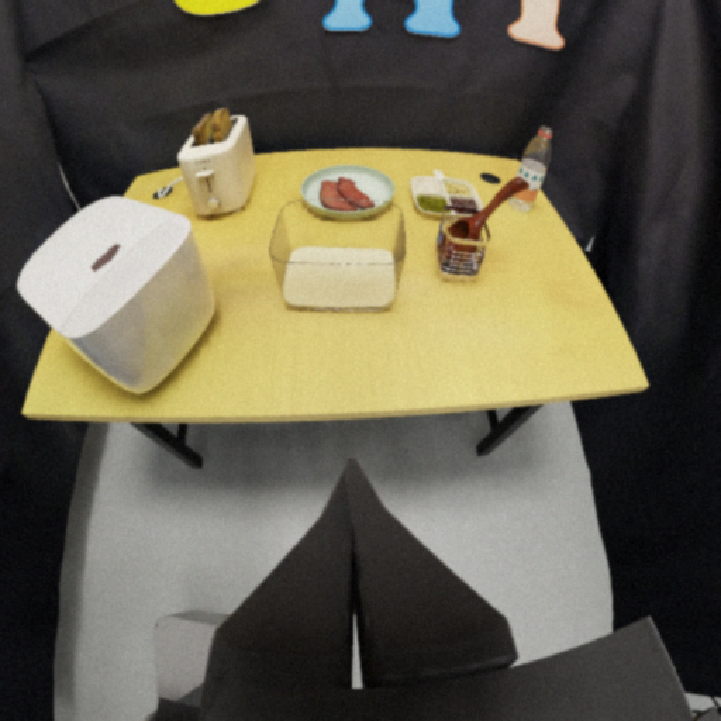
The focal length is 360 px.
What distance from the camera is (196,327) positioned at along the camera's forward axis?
0.502m

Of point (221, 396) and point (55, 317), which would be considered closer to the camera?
point (55, 317)

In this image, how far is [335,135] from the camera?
0.930m

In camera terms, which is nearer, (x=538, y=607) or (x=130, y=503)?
(x=538, y=607)

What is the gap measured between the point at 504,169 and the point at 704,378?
810 mm

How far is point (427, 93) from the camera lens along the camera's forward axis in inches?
32.07

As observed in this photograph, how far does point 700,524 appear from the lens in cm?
59.1

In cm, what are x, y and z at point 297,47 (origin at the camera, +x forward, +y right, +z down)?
(68.9, -16.6, -83.0)

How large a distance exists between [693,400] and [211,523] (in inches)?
59.75

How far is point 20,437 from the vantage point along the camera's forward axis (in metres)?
0.691

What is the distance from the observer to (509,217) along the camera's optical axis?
0.748 meters

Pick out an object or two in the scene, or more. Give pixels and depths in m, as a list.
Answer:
- brown wooden spoon (465, 228): 0.615 m
- toaster (227, 162): 0.616 m
- silver wire basket (449, 272): 0.622 m
- clear box (320, 290): 0.532 m
- white rice cooker (148, 276): 0.369 m
- light green plate (373, 178): 0.784 m

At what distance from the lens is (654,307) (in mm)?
822

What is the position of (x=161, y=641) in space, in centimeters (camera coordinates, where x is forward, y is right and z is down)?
(64.2, -52.7, 74.3)

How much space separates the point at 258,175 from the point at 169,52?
475mm

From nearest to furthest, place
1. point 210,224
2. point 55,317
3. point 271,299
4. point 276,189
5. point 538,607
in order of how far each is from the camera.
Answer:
point 55,317 → point 271,299 → point 210,224 → point 276,189 → point 538,607

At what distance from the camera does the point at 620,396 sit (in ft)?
3.276

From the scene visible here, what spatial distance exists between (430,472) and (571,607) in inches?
29.29
